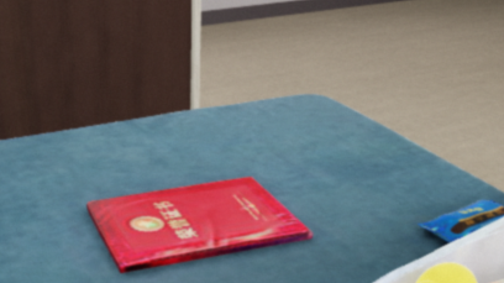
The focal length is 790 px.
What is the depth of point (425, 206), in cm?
94.6
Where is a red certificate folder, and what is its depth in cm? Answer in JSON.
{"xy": [188, 211], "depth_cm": 91.1}
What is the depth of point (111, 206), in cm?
92.0
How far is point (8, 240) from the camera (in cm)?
86.9
